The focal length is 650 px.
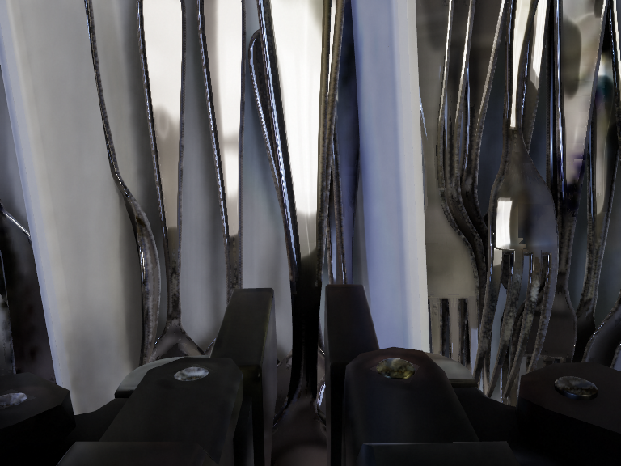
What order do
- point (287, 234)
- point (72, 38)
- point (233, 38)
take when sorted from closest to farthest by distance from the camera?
point (287, 234), point (72, 38), point (233, 38)

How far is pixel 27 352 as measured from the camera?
0.216 meters

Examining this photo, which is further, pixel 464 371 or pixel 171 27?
pixel 171 27

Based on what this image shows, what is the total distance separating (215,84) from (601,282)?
0.465 feet

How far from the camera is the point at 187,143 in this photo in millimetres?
204

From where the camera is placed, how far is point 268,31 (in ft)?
0.346

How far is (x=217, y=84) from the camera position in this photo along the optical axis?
0.636 feet

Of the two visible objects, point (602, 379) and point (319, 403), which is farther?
point (319, 403)

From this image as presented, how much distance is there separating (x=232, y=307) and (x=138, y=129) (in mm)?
115

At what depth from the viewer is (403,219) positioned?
0.527 ft

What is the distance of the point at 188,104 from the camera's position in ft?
0.662

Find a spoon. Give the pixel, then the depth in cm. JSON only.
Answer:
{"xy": [292, 95], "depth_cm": 10.7}

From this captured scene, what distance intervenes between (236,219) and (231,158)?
0.73 inches

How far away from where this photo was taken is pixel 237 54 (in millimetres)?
195

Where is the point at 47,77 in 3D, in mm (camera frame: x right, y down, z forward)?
(-65, -39, 160)

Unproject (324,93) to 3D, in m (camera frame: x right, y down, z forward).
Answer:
(0.002, -0.023, 0.109)

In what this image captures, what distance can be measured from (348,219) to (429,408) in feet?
0.426

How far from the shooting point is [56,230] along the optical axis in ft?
0.528

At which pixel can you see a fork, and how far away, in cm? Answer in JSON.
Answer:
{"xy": [518, 215], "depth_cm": 18.3}
